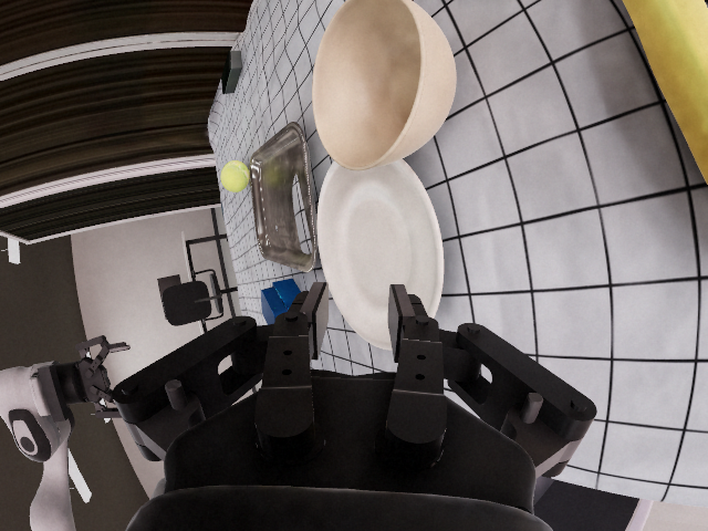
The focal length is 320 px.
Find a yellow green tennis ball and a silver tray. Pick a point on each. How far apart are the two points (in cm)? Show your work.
Yellow green tennis ball: pixel (231, 176), depth: about 57.6 cm
Silver tray: pixel (274, 177), depth: about 47.4 cm
Gap in the image plane: about 12.2 cm
Depth gap = 57.6 - 47.4 = 10.2 cm
Straight-line distance = sqrt(gap in the image plane^2 + depth gap^2) = sqrt(12.2^2 + 10.2^2) = 15.9 cm
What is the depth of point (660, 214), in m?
0.092
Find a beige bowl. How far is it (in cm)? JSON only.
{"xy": [375, 105], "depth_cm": 22.4}
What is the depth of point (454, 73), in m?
0.145
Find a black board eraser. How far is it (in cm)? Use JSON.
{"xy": [230, 72], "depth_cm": 55.2}
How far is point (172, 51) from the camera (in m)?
0.550
